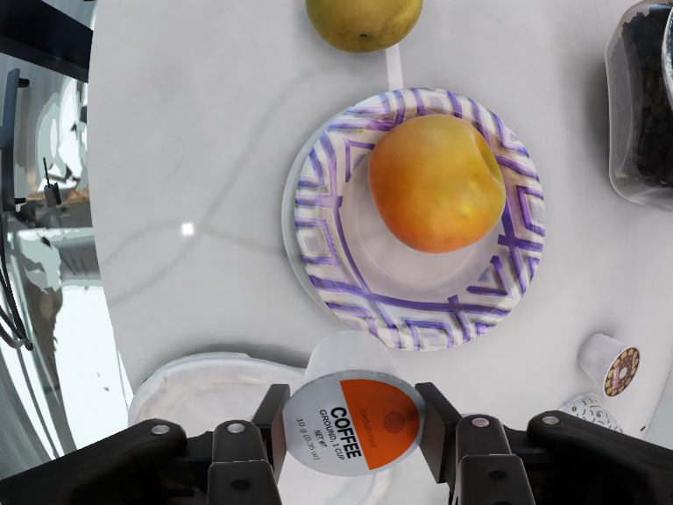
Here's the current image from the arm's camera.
The straight-line distance between the white plate at (196, 356) and the small cup at (352, 388) is 15 centimeters.
The camera is separated from the small cup at (352, 388) by 10 centimeters.
Of the two, pixel (527, 107) and pixel (626, 316), the farther is pixel (626, 316).
